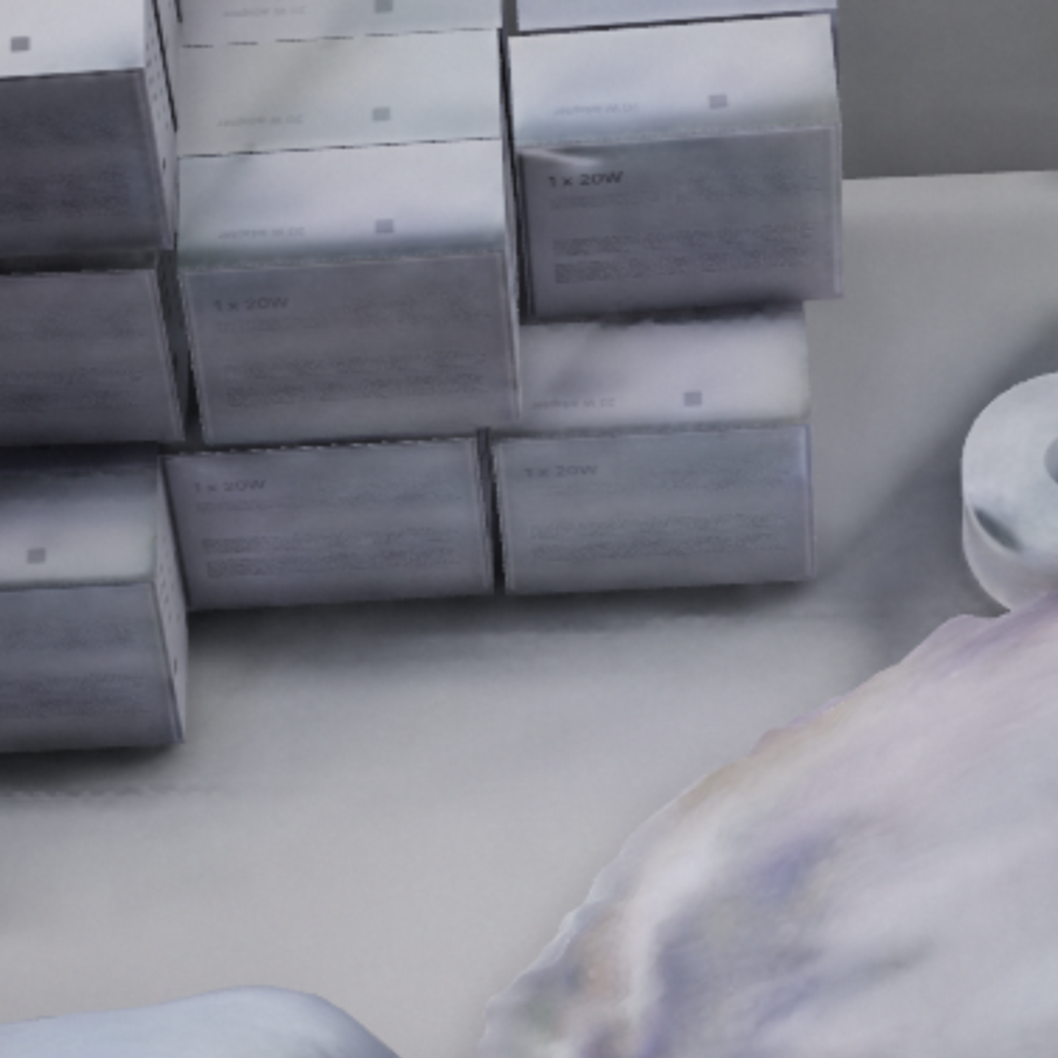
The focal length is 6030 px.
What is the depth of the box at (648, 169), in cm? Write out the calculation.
Physical size ≈ 9.8 cm
Opposite edges: (516, 179), (841, 156)
Size in pixels = √((841 - 516)² + (179 - 156)²) = 326 px
Distance = focal length · physical size / size in pixels = 6030 · 9.8 / 326 = 181.3 cm
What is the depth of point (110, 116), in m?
1.732
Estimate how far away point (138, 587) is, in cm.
180.8
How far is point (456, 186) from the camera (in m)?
1.791
